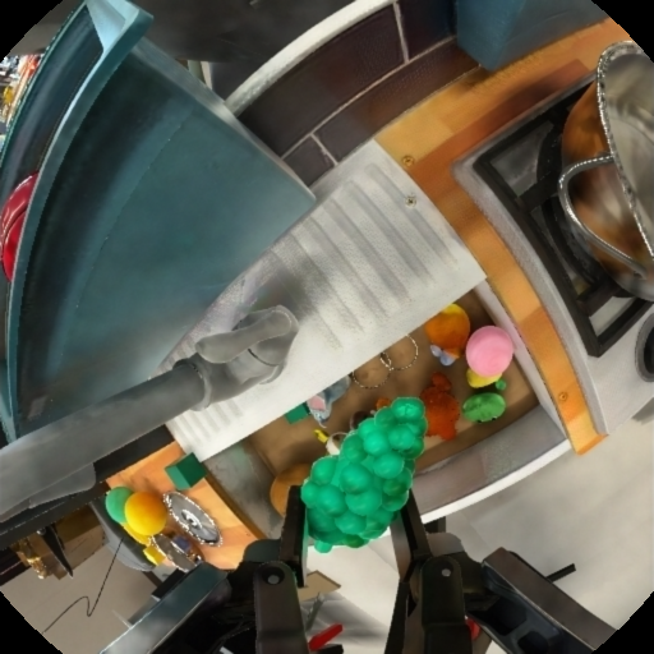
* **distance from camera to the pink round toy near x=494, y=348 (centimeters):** 19.6
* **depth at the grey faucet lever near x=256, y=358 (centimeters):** 14.3
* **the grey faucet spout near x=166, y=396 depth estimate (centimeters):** 11.7
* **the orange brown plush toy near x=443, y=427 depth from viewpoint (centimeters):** 21.3
